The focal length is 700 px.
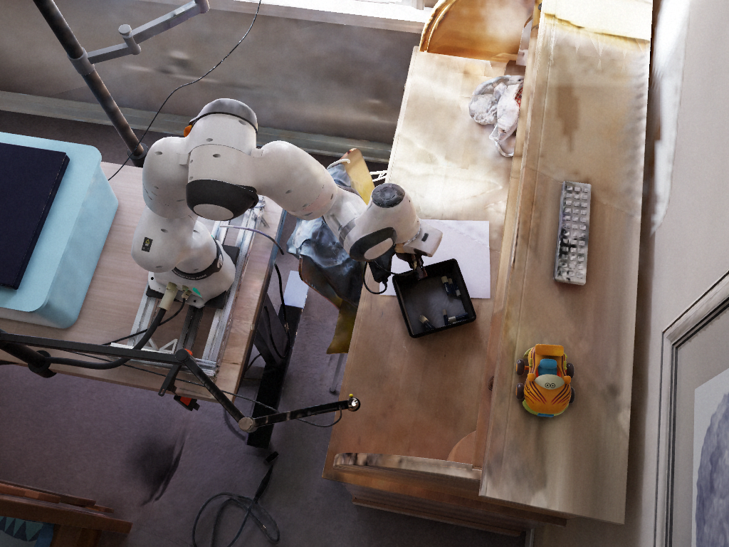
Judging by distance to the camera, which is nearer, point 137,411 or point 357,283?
point 357,283

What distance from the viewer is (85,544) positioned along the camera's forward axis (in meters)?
2.187

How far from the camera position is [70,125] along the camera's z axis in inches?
117.63

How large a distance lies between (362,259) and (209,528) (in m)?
1.305

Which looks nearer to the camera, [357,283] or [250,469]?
[357,283]

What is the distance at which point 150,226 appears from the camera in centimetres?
144.1

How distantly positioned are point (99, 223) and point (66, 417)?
98.1 cm

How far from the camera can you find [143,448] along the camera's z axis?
8.008 feet

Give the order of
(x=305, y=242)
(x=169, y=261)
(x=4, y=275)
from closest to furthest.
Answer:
(x=169, y=261)
(x=4, y=275)
(x=305, y=242)

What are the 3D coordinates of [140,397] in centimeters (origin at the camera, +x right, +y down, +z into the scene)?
(-80.1, 44.2, 251.2)

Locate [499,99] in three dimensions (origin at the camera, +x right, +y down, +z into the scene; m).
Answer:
(0.366, -0.472, 1.906)

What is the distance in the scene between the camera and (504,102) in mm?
1881

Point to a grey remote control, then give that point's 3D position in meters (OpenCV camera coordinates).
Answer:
[564,260], at (0.373, -0.025, 1.308)

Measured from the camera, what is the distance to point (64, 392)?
99.82 inches

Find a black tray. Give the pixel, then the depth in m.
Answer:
[426, 300], 1.765 m

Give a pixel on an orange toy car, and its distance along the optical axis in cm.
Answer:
[541,400], 118.6 cm

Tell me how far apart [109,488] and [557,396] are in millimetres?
1781

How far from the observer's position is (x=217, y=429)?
8.040 feet

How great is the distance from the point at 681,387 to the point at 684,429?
0.069m

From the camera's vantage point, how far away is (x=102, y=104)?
1.772m
